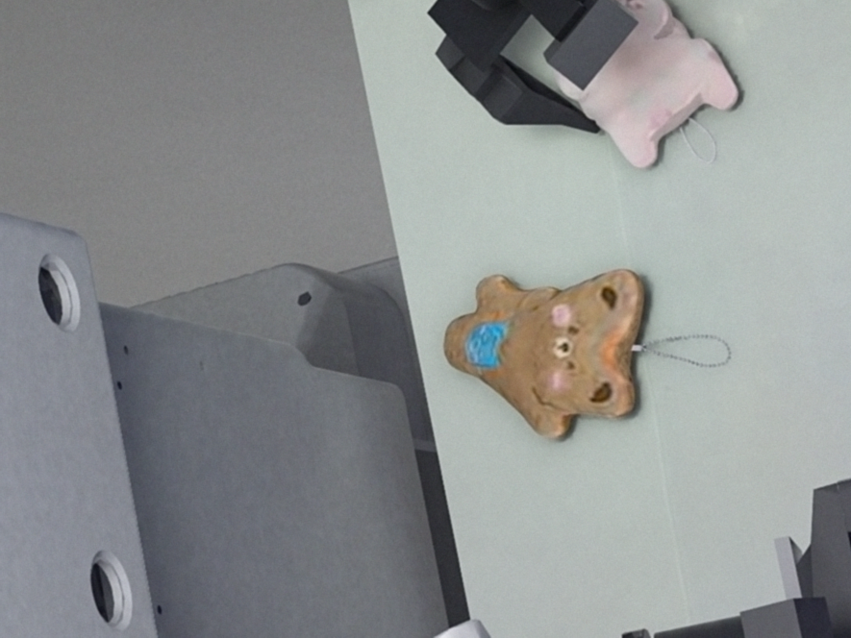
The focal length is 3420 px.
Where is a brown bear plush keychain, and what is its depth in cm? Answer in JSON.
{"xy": [551, 348], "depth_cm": 172.3}
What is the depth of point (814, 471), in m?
1.708
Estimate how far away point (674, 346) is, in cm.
174.3
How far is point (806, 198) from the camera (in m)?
1.726
